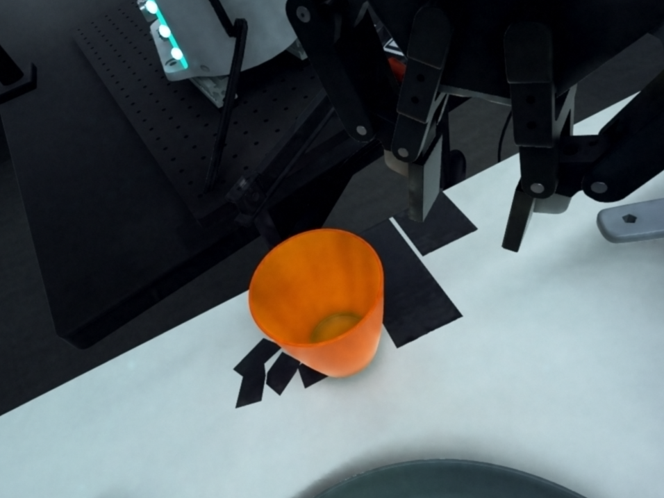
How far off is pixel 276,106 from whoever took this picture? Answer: approx. 49.6 centimetres
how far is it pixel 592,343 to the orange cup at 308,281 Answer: approx. 18.1 centimetres
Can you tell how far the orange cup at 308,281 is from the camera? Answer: approx. 30.9 centimetres
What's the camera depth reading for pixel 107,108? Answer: approx. 61.0 centimetres
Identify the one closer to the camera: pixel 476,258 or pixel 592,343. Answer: pixel 592,343
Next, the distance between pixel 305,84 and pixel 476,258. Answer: approx. 28.9 centimetres
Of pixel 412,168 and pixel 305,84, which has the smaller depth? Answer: pixel 412,168
